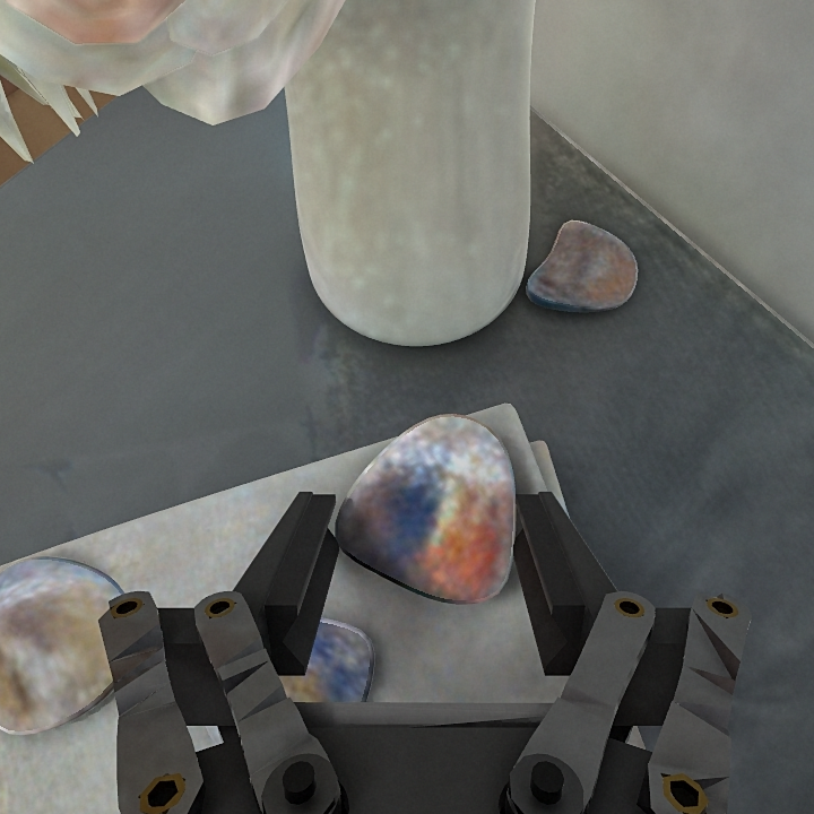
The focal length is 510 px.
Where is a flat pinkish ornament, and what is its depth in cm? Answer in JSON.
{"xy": [579, 284], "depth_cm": 29.4}
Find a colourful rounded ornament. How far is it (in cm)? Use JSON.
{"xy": [465, 510], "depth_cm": 17.1}
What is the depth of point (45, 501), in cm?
27.7
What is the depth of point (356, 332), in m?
0.294
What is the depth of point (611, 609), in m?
0.108
